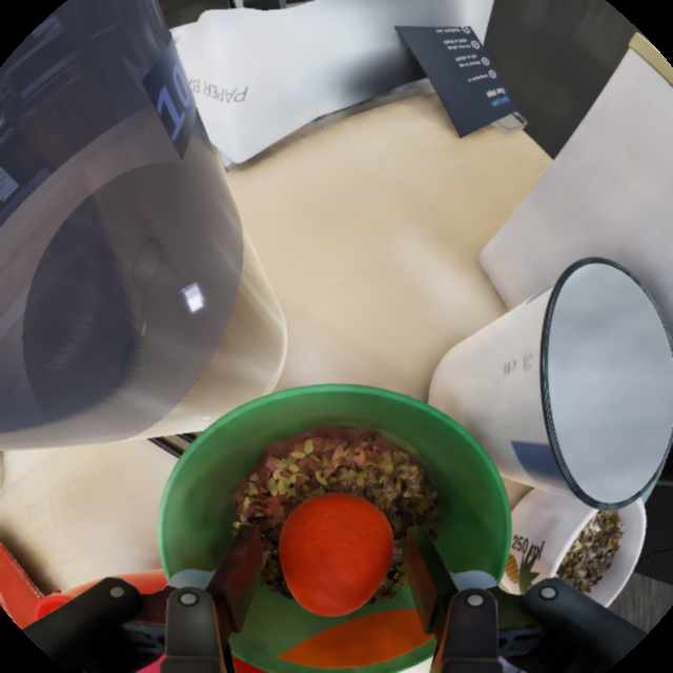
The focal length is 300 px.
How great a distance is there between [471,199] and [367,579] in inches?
8.66

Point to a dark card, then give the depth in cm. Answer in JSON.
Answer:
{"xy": [469, 110], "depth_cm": 18.5}

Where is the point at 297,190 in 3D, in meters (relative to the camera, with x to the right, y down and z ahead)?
(-0.026, -0.096, 0.178)

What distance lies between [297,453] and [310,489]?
0.060 feet

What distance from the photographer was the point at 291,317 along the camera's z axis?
0.16 m

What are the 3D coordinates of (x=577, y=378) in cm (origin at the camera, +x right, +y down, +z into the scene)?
(11.5, 2.0, 10.8)

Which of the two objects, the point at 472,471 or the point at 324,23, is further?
the point at 324,23

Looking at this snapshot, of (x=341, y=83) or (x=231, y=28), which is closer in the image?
(x=231, y=28)

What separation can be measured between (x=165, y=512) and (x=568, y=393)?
0.18m

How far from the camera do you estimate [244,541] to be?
7.7cm

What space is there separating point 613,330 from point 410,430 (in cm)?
9.3

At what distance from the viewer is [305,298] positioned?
0.16 meters

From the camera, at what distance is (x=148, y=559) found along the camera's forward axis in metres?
0.12

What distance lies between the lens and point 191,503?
0.282ft

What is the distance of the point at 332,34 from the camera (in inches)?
5.22

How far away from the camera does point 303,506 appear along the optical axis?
0.09m

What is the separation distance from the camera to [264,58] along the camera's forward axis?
0.13 metres

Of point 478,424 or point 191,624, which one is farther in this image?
point 478,424

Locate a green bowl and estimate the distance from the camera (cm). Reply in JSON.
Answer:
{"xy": [395, 635], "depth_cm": 7.5}
